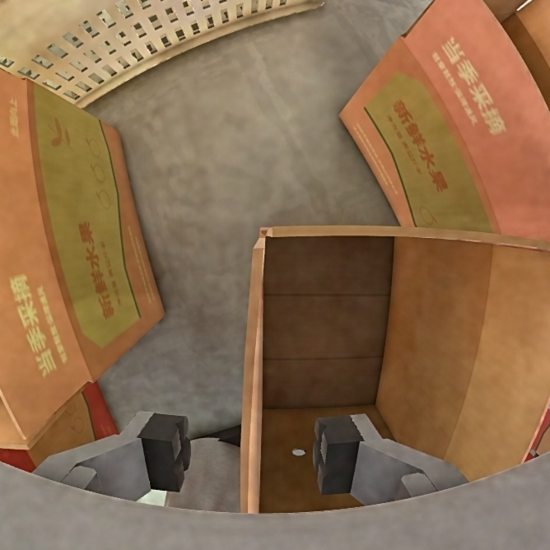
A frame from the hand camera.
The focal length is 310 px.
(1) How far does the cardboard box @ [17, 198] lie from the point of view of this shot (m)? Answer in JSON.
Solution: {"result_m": 0.154}
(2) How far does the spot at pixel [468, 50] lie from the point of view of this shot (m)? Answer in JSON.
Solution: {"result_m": 0.122}
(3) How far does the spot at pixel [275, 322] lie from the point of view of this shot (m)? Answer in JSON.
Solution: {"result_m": 0.394}
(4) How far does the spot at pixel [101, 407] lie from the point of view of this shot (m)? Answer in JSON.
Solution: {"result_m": 0.395}
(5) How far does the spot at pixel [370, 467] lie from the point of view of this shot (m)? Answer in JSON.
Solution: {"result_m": 0.062}
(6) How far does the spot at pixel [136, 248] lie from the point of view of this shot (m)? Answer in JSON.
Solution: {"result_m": 0.346}
